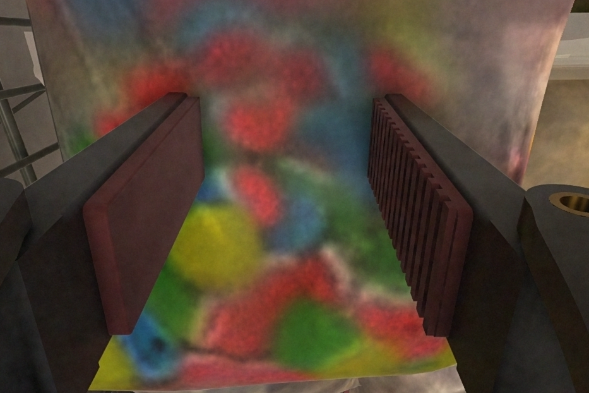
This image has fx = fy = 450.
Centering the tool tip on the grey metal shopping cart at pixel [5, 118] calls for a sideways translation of 11.4 cm left.
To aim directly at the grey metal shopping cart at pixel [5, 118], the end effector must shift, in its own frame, down.
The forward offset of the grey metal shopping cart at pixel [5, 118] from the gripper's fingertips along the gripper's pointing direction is 5.9 cm.
